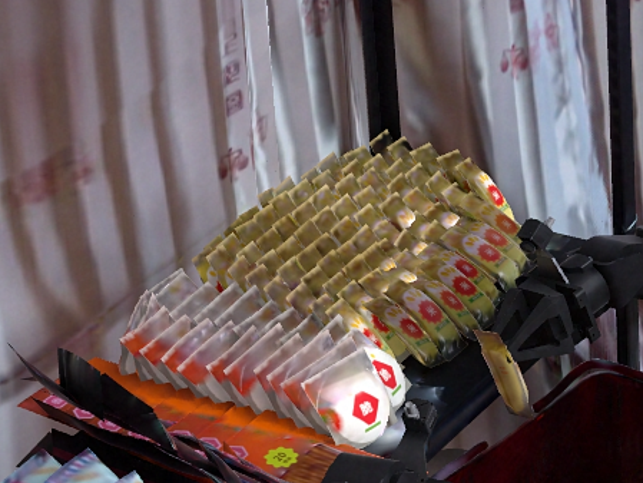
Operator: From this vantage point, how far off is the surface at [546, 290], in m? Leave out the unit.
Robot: 3.49
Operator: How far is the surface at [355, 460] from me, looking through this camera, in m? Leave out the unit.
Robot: 3.06
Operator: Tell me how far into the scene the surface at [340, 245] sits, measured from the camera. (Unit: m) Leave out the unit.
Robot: 3.85
